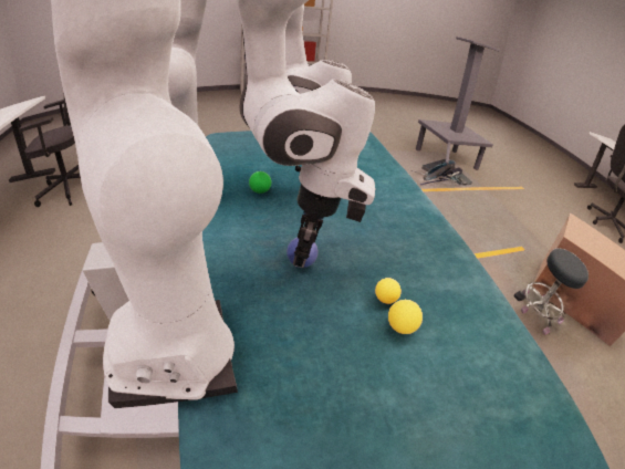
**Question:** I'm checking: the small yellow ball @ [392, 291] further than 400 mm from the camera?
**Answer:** yes

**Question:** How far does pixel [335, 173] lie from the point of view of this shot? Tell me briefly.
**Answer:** Roughly 488 mm from the viewpoint.

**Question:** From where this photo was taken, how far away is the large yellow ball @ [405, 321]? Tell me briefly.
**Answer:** Roughly 513 mm from the viewpoint.

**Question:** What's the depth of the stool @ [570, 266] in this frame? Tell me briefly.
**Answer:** Roughly 1241 mm.

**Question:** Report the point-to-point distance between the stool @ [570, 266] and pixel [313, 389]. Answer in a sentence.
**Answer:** That's roughly 1508 mm.

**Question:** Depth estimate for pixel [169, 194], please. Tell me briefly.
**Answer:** Roughly 184 mm.

